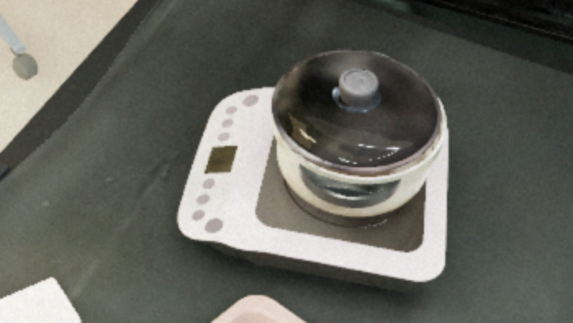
What's the distance to the black pot lid seen at (x=382, y=131) from the camera position?
[A] 53.8 cm
[B] 115.9 cm
Answer:
A
Compute the depth of the spot at pixel (x=441, y=77) in camera coordinates.
[A] 33.2 cm
[B] 72.2 cm
Answer:
B
Estimate the distance between the camera and the spot at pixel (x=28, y=304).
[A] 14.1 cm
[B] 54.7 cm
[C] 7.1 cm
[D] 27.7 cm
Answer:
B
What distance is the spot at pixel (x=261, y=50) from the camera at?
[A] 27.1 cm
[B] 73.6 cm
[C] 44.7 cm
Answer:
B
How far back from the lens is the spot at pixel (x=509, y=256)?
[A] 252.8 cm
[B] 97.0 cm
[C] 156.6 cm
[D] 60.1 cm
Answer:
D
Need the camera-distance difference: the spot at pixel (x=77, y=156) minus the spot at pixel (x=415, y=169).
[A] 5.8 cm
[B] 3.1 cm
[C] 10.7 cm
[D] 1.7 cm
Answer:
C
